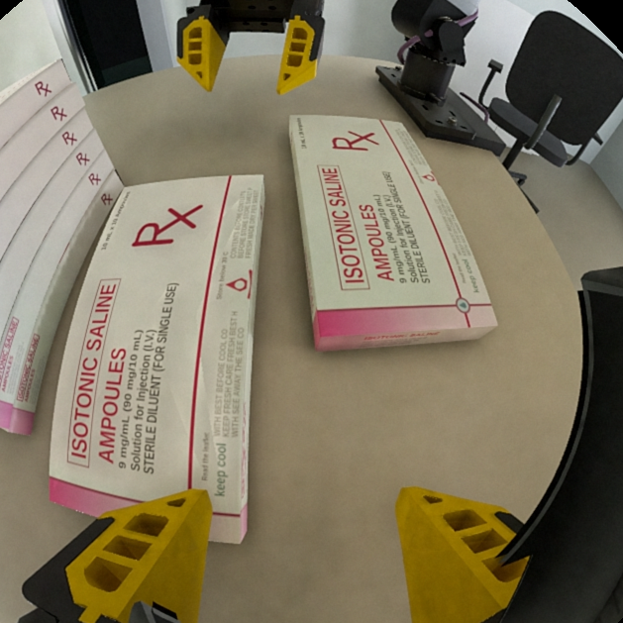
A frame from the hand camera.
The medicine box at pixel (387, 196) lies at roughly 196 millimeters from the camera.
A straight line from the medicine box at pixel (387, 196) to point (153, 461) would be 215 millimeters long.
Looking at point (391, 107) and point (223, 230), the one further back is point (391, 107).
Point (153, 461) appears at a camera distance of 112 millimeters.
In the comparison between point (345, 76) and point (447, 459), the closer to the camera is point (447, 459).
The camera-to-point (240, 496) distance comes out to 110 millimeters.
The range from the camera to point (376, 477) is 139 millimeters.
